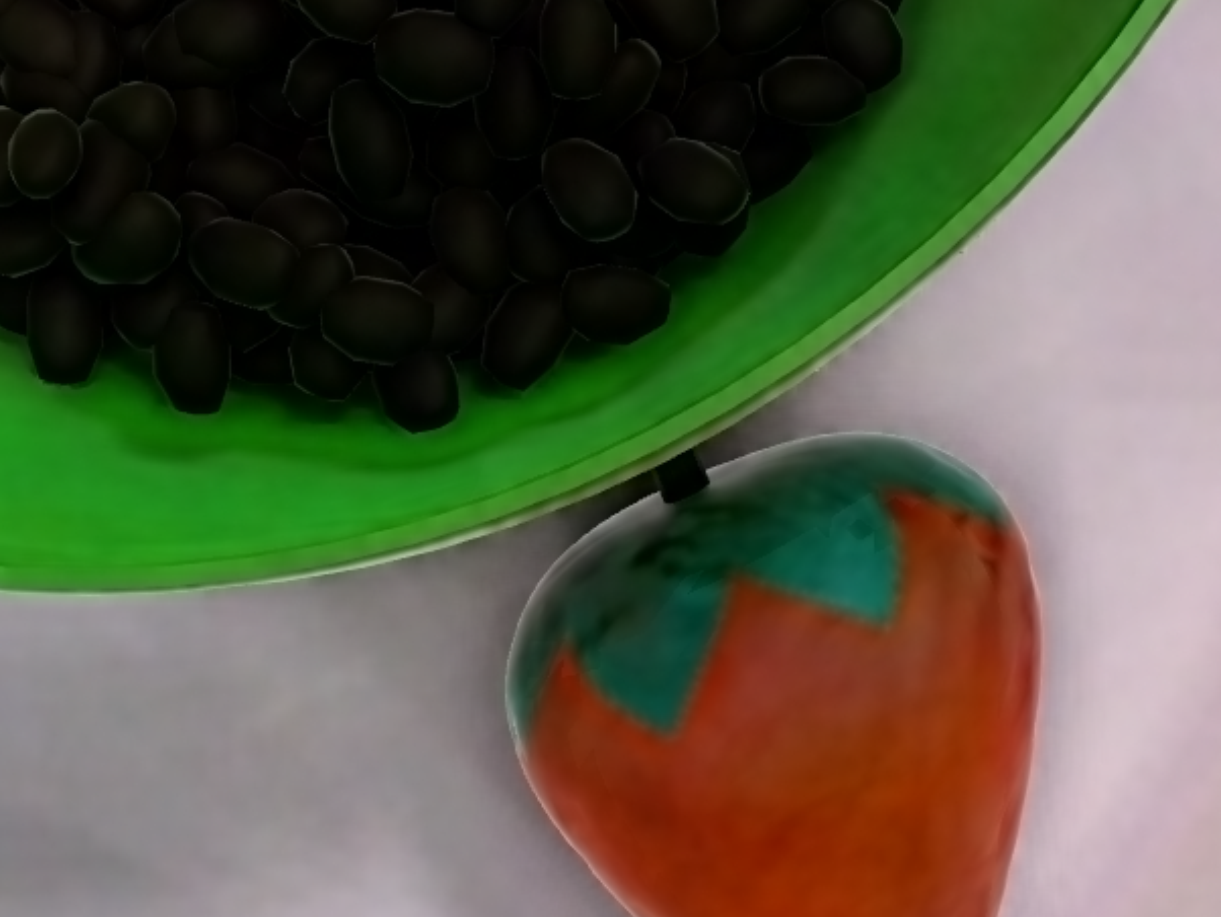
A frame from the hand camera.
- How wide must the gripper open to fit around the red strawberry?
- around 4.3 cm
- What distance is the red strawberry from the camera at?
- around 13.6 cm
